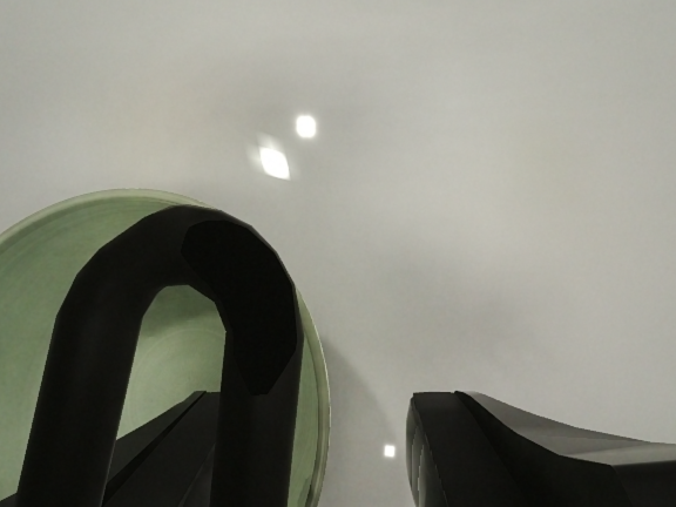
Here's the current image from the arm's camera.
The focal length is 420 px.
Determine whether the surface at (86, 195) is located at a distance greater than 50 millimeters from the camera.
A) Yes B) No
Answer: A
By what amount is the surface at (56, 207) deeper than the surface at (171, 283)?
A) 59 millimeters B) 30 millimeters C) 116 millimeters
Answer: C
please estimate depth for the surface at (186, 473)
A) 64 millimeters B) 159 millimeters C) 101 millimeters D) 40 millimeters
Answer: A
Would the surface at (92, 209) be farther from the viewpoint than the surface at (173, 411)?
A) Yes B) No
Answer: A
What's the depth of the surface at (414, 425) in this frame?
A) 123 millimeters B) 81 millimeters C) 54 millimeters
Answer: B
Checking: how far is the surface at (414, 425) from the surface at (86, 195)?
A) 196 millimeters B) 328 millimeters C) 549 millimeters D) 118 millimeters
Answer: D
